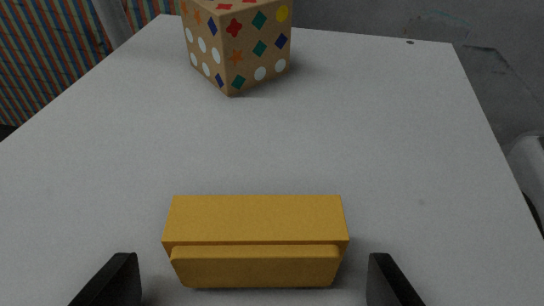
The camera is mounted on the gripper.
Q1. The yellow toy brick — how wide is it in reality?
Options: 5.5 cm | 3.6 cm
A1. 3.6 cm

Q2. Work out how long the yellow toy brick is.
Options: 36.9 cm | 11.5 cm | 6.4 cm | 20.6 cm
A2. 6.4 cm

